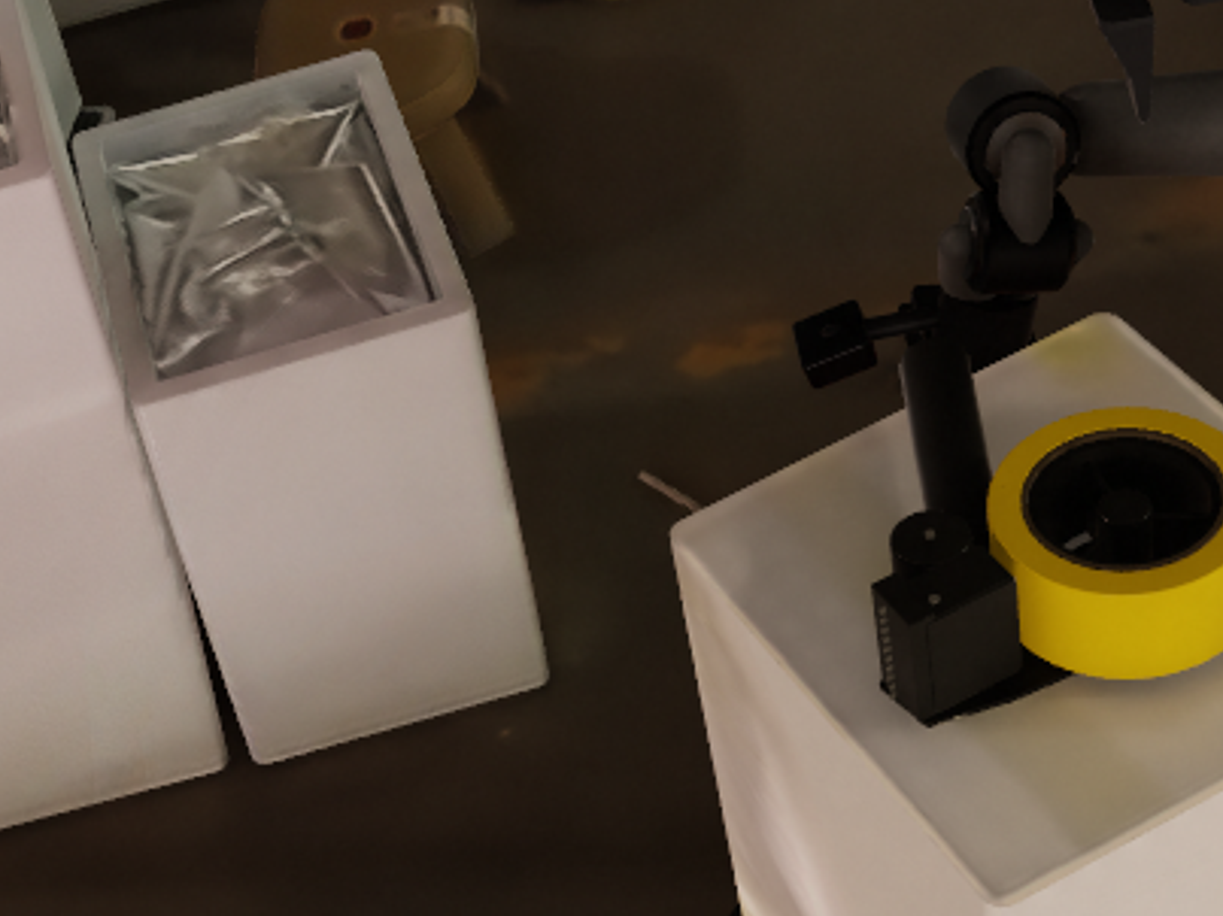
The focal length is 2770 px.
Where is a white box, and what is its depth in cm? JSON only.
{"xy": [426, 456], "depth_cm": 208.0}
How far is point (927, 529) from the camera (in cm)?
108.5
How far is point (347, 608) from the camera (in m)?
2.176
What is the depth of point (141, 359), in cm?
201.8
